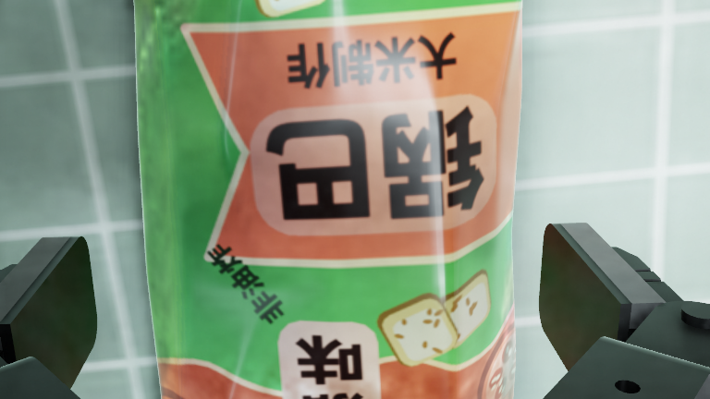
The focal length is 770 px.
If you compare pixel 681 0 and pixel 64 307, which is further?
pixel 681 0

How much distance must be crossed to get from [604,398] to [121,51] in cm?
14.4

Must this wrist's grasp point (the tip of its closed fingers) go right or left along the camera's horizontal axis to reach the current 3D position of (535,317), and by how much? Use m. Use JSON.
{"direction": "right", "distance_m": 0.056}

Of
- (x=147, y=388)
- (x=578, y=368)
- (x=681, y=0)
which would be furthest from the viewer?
(x=147, y=388)

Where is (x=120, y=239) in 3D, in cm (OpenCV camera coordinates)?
(-6.0, 1.0, 19.6)

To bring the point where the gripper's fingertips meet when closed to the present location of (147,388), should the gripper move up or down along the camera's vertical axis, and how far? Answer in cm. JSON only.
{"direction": "down", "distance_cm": 3.9}

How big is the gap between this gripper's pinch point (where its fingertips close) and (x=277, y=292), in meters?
0.016

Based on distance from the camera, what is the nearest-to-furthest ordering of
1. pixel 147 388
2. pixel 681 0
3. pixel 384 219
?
pixel 384 219 → pixel 681 0 → pixel 147 388

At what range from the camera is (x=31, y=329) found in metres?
0.113

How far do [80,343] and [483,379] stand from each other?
0.294 ft

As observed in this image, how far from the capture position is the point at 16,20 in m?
0.179

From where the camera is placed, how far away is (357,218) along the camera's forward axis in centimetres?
15.5

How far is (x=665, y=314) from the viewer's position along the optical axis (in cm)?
10.4

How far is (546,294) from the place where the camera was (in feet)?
0.476

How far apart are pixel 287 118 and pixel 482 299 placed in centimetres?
5.9

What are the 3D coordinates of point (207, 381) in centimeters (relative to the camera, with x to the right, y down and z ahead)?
(-3.3, 4.1, 17.1)

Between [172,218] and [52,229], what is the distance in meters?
0.047

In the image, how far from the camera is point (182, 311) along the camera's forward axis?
17.0cm

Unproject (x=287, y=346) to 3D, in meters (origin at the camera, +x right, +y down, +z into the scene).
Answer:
(-0.015, 0.032, 0.164)

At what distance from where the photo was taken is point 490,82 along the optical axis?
159 mm

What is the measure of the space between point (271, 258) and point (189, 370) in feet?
0.116

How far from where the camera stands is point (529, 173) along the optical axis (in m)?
0.196

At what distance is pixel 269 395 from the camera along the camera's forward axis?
16.7 centimetres

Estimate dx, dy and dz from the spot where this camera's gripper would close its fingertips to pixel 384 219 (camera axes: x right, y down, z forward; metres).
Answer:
(0.013, -0.009, 0.004)

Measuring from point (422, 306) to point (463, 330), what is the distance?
1.2cm

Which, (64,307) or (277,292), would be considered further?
(277,292)
